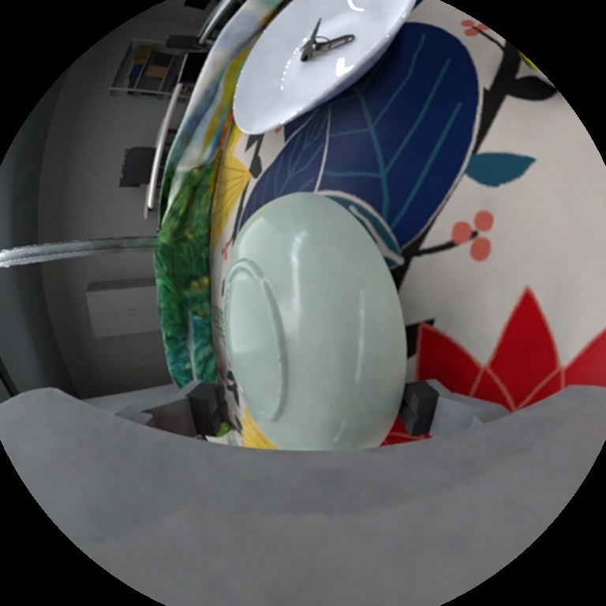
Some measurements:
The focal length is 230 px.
Query: How far does the camera sit from pixel (308,269)?
(A) 9.1 centimeters
(B) 17.8 centimeters
Result: A
Query: Camera-wise, the light green plate at pixel (342,308) or the metal clamp at pixel (321,46), which is closer?
(A) the light green plate
(B) the metal clamp
Result: A
Query: Depth to pixel (447,321), please.
(A) 19.0 centimeters
(B) 9.2 centimeters
(C) 39.1 centimeters
Result: B
Query: Tell me the distance from the viewpoint to pixel (511,287).
(A) 6.8 centimeters
(B) 3.9 centimeters
Result: A
Query: Quick one: depth of pixel (484,131)?
(A) 3.9 centimeters
(B) 6.1 centimeters
Result: B
Query: How far does pixel (237,161) lie from the point of view of this shot?
(A) 10.8 centimeters
(B) 23.0 centimeters
Result: B
